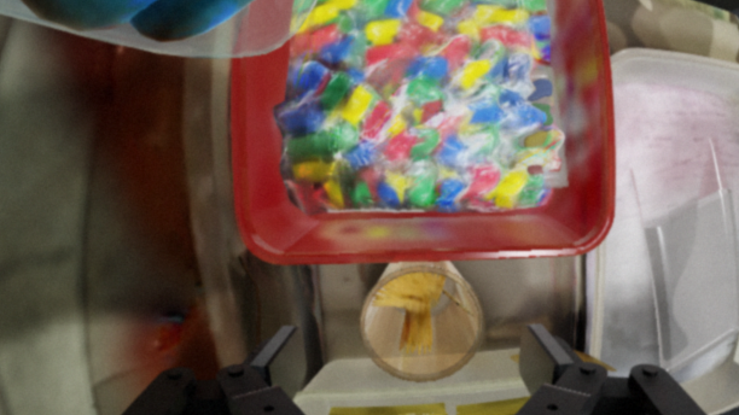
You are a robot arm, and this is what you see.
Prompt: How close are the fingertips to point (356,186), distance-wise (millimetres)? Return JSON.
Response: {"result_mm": 107}

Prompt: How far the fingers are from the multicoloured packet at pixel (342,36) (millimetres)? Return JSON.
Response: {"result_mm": 172}

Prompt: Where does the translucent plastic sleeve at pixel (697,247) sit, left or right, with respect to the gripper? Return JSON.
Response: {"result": "right"}

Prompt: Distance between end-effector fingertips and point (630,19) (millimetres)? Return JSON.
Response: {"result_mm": 271}

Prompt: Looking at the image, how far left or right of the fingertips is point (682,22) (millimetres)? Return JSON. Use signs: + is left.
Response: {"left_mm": -216}

